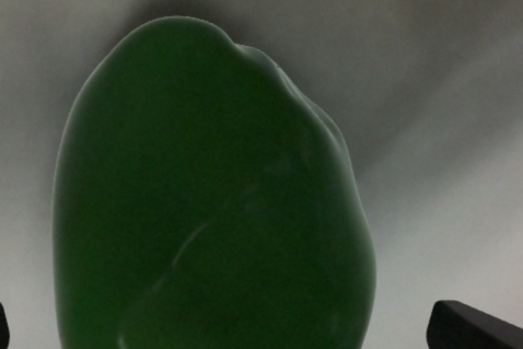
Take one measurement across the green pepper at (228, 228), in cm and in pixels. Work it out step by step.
Real size ≈ 6.6 cm
Opposite edges: (51, 228), (369, 228)
Apparent size = 369 - 51 = 318 px
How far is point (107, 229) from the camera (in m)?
0.100
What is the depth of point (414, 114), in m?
0.162
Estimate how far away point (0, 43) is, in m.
0.134
